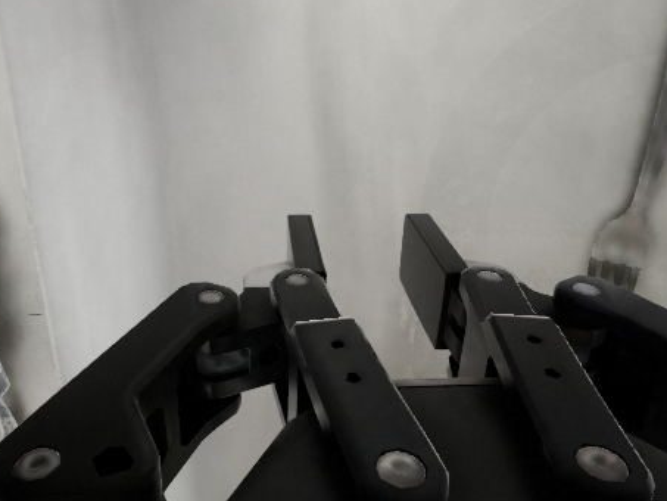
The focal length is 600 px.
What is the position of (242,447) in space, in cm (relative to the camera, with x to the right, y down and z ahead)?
(-3.8, 8.1, 25.0)

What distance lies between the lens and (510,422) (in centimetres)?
9.5

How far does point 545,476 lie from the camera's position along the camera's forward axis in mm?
82

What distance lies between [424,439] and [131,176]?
133mm

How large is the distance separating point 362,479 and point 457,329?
0.073 meters

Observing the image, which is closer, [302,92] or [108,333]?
[108,333]

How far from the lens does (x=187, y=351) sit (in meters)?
0.106

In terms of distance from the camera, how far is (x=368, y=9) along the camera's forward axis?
0.324 metres

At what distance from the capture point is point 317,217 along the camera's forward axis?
1.050ft

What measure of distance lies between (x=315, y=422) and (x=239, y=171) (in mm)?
159

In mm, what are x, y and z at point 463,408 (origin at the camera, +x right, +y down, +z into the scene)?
(20, 25, 98)

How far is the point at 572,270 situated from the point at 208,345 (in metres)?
0.284

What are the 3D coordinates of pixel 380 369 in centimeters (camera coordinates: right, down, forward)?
(0.7, 1.8, 9.4)

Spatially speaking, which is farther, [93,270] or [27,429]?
[93,270]

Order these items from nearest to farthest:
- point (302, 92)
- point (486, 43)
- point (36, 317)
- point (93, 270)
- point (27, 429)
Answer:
point (27, 429) → point (93, 270) → point (36, 317) → point (302, 92) → point (486, 43)

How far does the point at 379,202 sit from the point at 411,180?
0.023 meters

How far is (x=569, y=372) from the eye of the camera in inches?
3.79

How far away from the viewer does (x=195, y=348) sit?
0.357 ft

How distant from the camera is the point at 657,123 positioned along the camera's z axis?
0.312 meters

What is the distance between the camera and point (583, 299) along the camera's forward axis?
126 millimetres

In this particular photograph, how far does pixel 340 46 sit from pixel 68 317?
0.681ft

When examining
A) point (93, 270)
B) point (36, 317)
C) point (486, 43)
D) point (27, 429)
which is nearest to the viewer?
point (27, 429)
